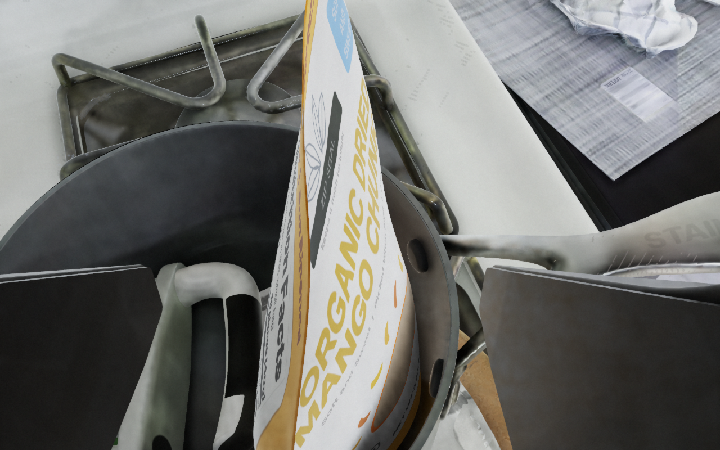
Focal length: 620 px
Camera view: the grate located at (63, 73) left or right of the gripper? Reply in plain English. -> I'd say left.
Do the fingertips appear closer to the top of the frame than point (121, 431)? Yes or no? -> Yes.
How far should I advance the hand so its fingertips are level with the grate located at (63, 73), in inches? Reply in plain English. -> Something like 12.1 inches.
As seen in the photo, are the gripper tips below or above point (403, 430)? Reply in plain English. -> In the photo, the gripper tips are above point (403, 430).
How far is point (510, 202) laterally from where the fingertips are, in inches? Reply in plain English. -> Something like 4.0 inches to the right.
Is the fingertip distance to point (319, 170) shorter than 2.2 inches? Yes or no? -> yes
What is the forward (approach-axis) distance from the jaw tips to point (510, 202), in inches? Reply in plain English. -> 8.5 inches ahead.
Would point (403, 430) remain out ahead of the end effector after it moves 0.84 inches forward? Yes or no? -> yes
